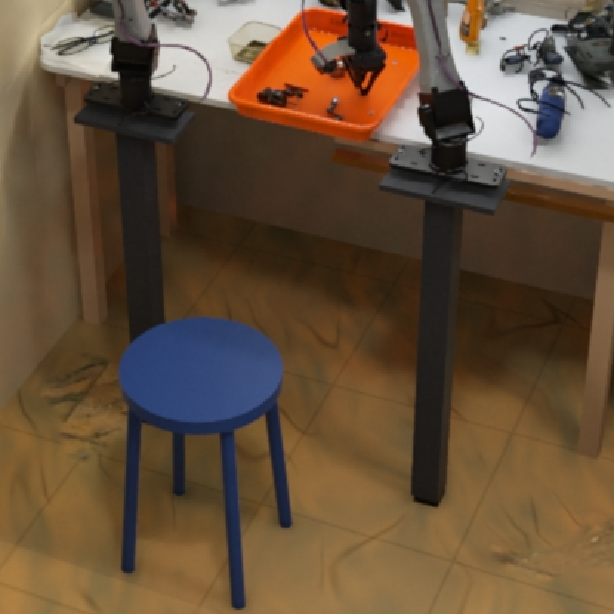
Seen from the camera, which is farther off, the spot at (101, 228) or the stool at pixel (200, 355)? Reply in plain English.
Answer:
The spot at (101, 228), by depth.
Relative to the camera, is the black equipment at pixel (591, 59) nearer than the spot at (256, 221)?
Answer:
yes
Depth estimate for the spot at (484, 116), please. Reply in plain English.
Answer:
The depth is 3.41 m.
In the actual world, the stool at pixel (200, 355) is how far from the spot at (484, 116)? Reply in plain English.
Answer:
~0.71 m
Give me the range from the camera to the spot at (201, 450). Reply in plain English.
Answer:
I'd estimate 3.75 m.
